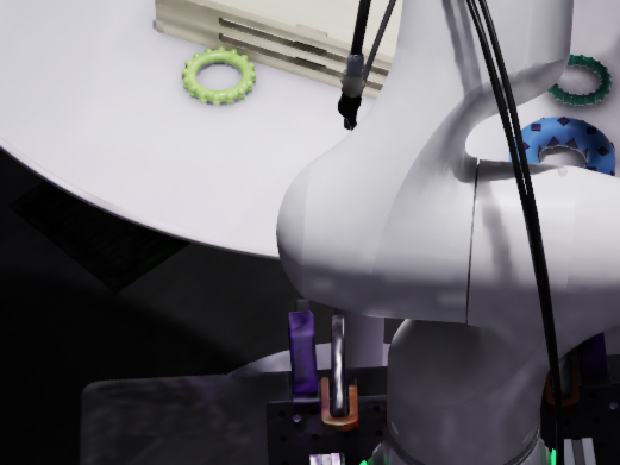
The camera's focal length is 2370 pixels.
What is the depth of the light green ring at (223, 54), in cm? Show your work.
Actual size ~ 6.6 cm
Edge pixels: (182, 79), (255, 72)
Size in pixels = sqrt((255 - 182)**2 + (79 - 72)**2) = 73 px
Depth = focal length * actual size / size in pixels = 2370 * 6.6 / 73 = 214.3 cm
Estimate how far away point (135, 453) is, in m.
1.896
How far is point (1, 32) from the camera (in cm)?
219.0
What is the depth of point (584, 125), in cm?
214.3
